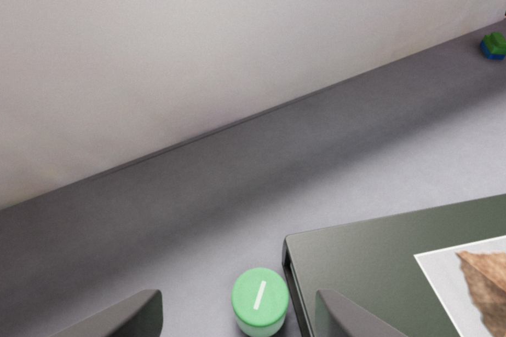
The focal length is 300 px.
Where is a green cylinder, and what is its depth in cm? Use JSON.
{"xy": [266, 296], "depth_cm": 14.5}
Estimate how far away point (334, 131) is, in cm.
25.9
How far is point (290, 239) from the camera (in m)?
0.157
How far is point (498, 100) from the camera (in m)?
0.284
